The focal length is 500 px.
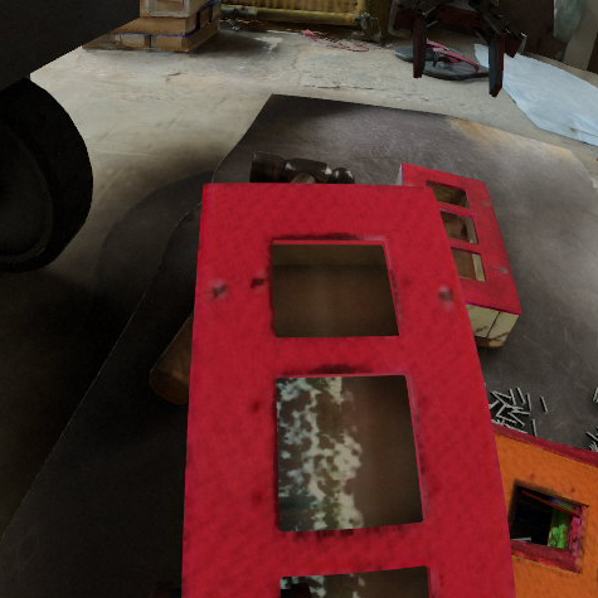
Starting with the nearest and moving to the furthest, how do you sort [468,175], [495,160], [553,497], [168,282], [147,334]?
[553,497] → [147,334] → [168,282] → [468,175] → [495,160]

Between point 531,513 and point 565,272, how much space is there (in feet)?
0.860

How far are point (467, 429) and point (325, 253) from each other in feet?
0.274

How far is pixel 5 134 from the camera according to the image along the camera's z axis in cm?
28.4

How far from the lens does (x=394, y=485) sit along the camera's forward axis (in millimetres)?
147

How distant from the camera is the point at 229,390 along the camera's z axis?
0.128 metres

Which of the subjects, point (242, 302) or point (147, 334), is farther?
point (147, 334)

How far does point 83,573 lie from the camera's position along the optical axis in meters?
0.191

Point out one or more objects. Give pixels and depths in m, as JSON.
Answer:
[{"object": "red frame panel", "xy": [497, 268], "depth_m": 0.340}]

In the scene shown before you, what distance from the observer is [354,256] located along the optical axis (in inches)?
7.26

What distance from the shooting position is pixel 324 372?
0.436 ft

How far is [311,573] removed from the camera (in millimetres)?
105

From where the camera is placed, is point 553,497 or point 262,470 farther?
point 553,497

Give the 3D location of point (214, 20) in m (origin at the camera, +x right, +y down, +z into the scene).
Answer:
(-0.187, -0.652, 1.036)

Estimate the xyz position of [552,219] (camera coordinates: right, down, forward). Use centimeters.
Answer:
(27.6, -8.2, 49.3)

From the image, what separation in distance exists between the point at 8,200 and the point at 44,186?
4.2 cm

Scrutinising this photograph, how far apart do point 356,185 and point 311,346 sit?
0.065 m

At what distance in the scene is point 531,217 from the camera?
490 millimetres
